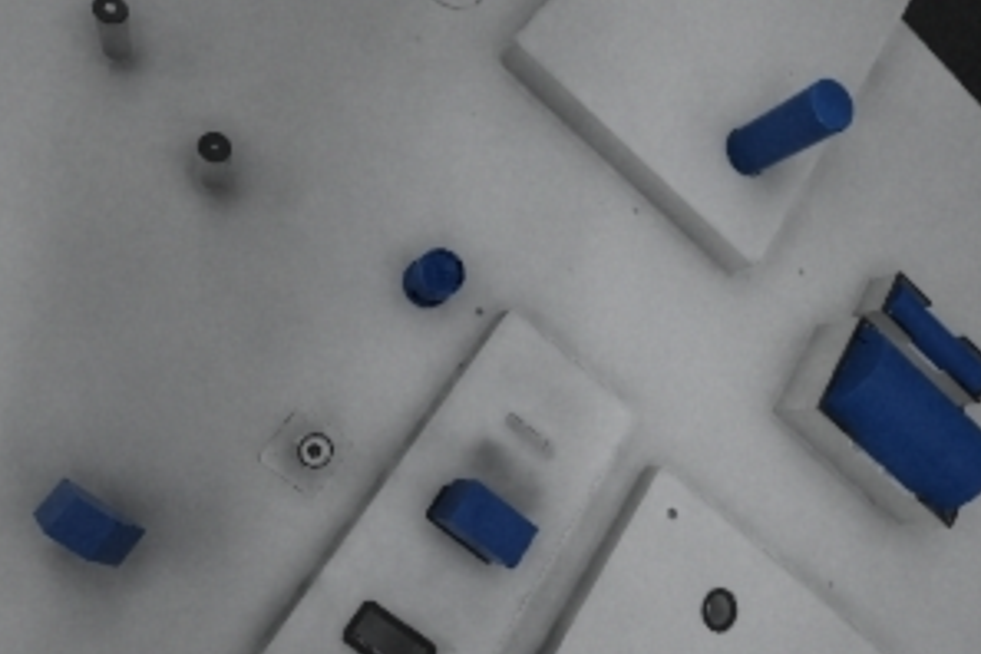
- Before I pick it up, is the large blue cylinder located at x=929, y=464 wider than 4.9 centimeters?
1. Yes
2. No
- 2
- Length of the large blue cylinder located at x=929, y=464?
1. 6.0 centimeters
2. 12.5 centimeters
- 1
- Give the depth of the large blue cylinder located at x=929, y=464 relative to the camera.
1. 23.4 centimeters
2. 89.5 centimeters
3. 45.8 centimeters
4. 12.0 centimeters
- 1
